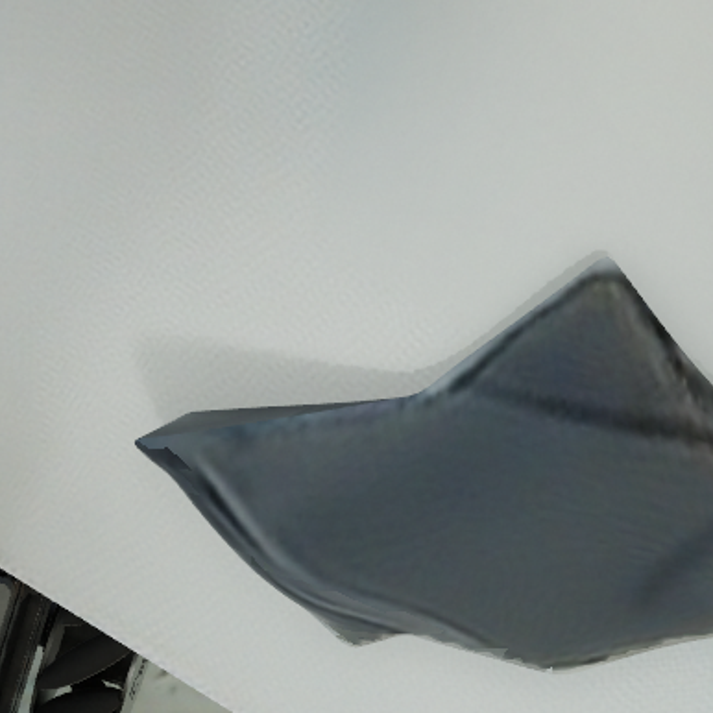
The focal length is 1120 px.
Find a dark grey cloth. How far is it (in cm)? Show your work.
Position in the image: (652, 527)
Edges: (533, 308), (568, 673)
Size in pixels = √((568 − 533)² + (673 − 308)²) = 367 px
Actual size ≈ 8.7 cm
Depth = focal length × actual size ÷ size in pixels = 1120 × 8.7 ÷ 367 = 26.6 cm
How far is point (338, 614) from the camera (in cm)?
25.0
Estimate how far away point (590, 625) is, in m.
0.257
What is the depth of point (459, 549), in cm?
24.7
